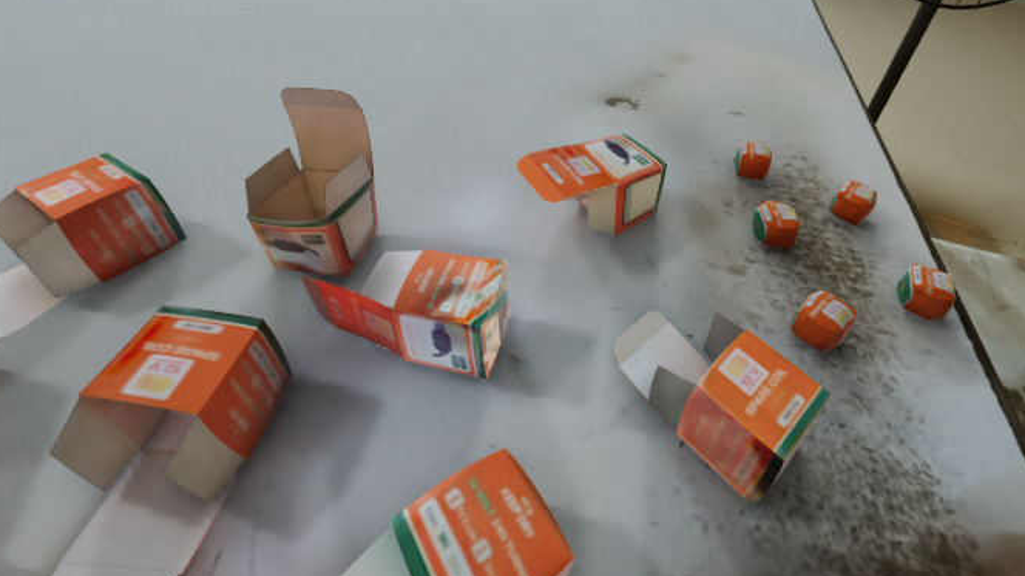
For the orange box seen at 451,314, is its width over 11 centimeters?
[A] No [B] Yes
A

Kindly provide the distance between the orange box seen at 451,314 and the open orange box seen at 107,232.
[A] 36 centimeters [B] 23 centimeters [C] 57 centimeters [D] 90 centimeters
B

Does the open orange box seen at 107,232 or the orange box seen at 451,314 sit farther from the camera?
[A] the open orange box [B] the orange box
A

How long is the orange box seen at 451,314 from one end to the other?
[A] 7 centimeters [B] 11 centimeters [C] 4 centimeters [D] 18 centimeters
B

